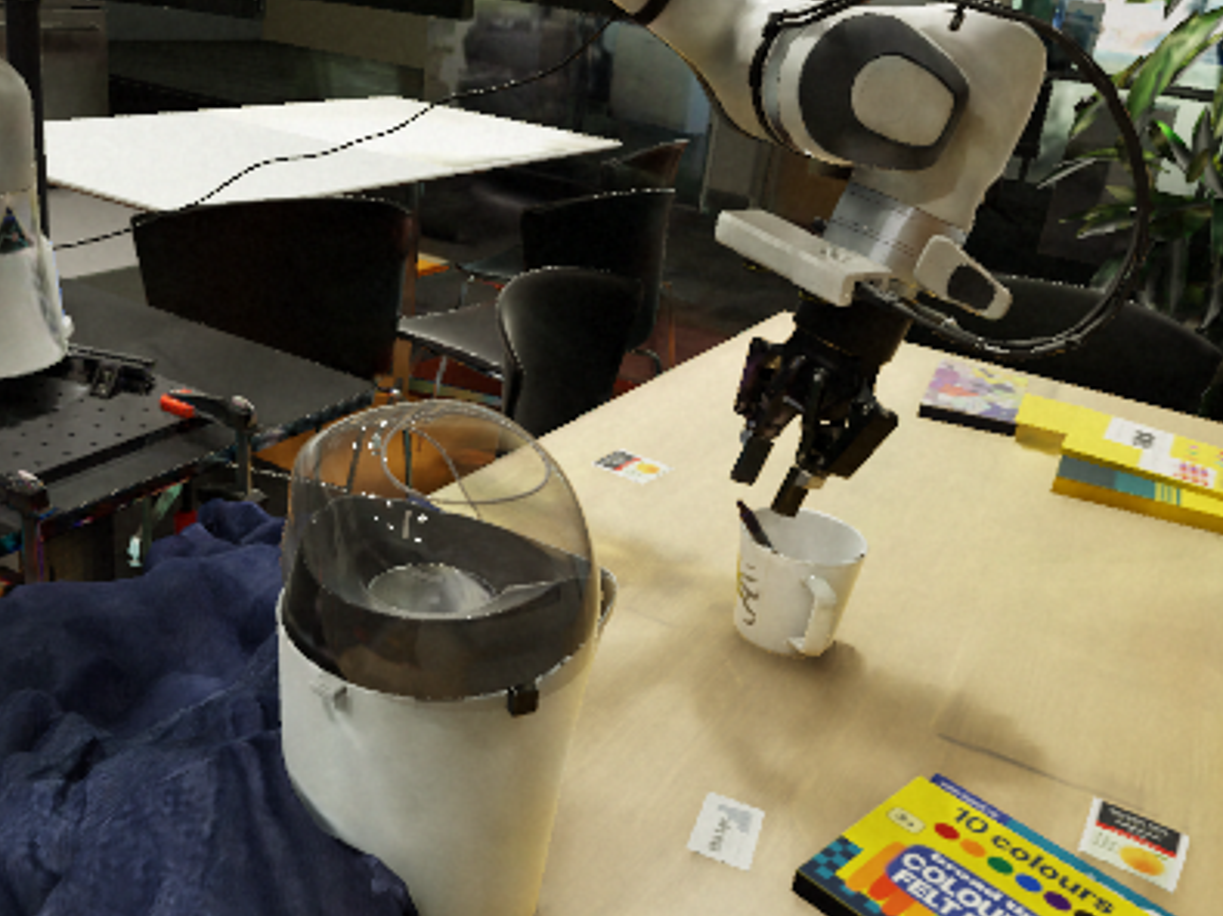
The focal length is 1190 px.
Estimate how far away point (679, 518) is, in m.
1.104
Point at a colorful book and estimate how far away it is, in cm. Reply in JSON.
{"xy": [948, 391], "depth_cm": 146.5}
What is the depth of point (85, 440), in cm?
94.1
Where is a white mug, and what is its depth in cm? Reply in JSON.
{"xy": [778, 586], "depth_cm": 87.0}
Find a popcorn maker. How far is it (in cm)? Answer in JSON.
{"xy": [444, 781], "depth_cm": 51.4}
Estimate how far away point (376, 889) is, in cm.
52.8
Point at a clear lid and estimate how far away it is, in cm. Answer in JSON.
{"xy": [515, 561], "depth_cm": 48.0}
